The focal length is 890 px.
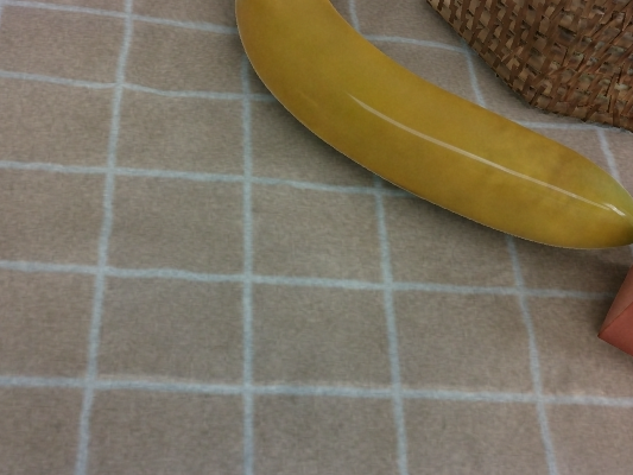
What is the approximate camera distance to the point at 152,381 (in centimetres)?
26.9

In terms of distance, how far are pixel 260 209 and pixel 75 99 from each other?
0.079 meters

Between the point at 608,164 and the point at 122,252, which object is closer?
the point at 122,252

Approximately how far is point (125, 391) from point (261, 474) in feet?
0.157

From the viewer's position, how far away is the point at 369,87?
0.302 m

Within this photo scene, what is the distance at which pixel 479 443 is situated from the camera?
277 millimetres

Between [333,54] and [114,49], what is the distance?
0.087m

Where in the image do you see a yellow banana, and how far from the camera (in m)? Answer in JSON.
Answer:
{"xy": [413, 122], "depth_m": 0.299}

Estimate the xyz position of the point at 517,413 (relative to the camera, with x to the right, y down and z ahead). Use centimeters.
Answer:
(6.4, 5.6, 28.5)

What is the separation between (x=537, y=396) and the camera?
0.951 ft

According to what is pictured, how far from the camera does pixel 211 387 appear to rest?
10.70 inches

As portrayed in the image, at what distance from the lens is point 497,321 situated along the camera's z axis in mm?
301

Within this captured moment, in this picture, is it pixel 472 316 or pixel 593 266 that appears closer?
pixel 472 316

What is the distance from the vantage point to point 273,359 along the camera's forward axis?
280 millimetres

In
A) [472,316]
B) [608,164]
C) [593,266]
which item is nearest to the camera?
[472,316]

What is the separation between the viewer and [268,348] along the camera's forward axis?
282mm

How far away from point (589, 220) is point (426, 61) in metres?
0.102

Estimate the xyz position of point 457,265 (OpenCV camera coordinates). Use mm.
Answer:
(49, 10, 311)
